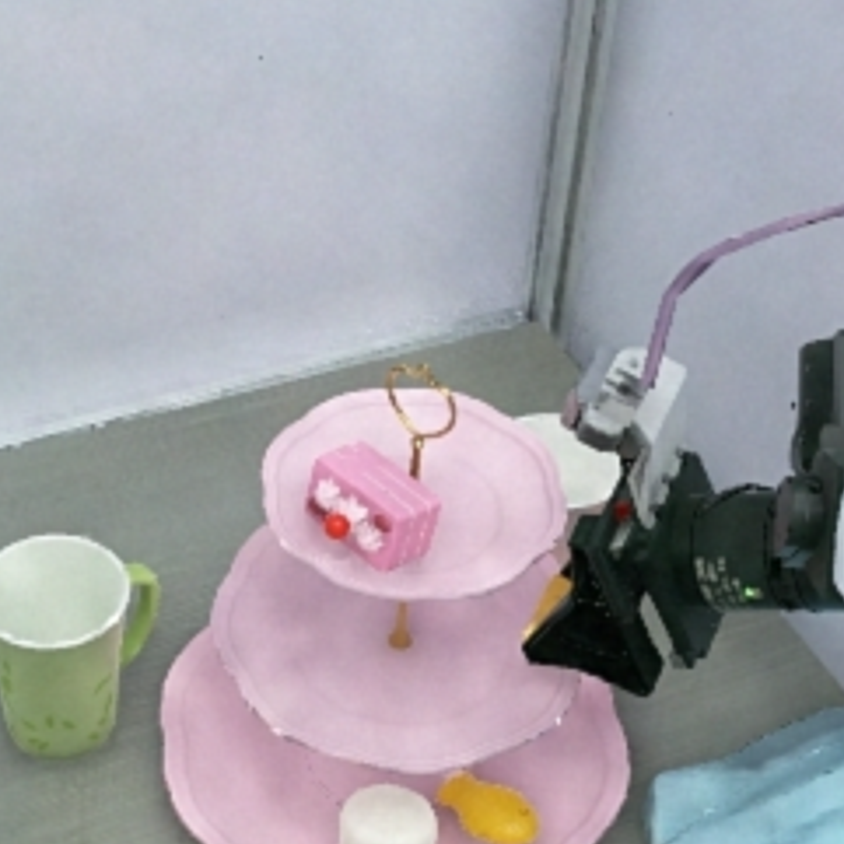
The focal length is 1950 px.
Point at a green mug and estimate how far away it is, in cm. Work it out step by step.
Position in the image: (64, 604)
Edge pixels: (12, 735), (89, 539)
Apparent span = √((89 − 12)² + (735 − 539)²) = 211 px
True span ≈ 12.3 cm
Distance = focal length × true span / apparent span = 1950 × 12.3 / 211 = 113.7 cm
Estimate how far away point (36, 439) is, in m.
1.375
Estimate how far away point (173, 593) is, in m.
1.238
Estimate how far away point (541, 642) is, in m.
1.006
